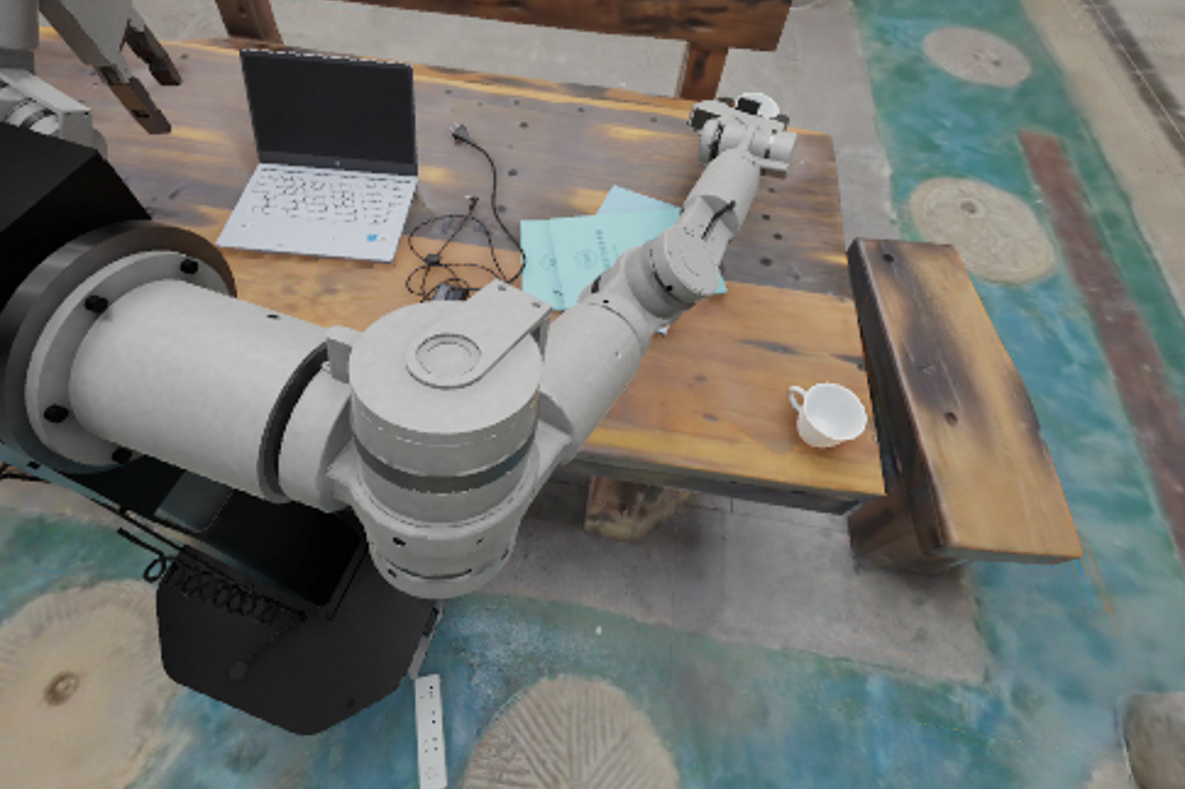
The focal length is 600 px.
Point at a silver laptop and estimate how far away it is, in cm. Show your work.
Pixel: (333, 125)
Edge pixels: (313, 256), (331, 56)
Span in pixels = sqrt((331 - 313)^2 + (256 - 56)^2) = 201 px
Actual span: about 36.9 cm
Distance from the camera = focal length * actual span / span in pixels = 600 * 36.9 / 201 = 110.1 cm
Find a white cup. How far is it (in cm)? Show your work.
Pixel: (824, 421)
Edge pixels: (796, 421), (859, 401)
Span in pixels = sqrt((859 - 796)^2 + (421 - 401)^2) = 66 px
Actual span: about 9.7 cm
Distance from the camera = focal length * actual span / span in pixels = 600 * 9.7 / 66 = 88.2 cm
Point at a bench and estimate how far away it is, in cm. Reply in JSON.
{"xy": [966, 467], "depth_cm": 124.6}
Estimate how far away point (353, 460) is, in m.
0.36
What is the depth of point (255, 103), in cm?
114.2
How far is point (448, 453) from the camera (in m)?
0.30
